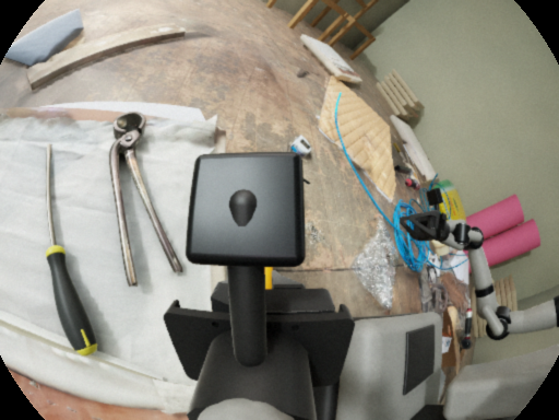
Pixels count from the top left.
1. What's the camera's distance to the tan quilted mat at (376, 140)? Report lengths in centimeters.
About 116.9cm.
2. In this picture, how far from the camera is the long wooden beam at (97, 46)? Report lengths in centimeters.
About 35.5cm.
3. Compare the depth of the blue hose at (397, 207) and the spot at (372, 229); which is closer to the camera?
The spot at (372, 229).
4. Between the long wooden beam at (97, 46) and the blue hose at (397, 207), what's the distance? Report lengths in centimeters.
About 136.7cm.
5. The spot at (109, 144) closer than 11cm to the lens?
No.
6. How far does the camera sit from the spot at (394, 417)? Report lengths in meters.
About 0.252m.
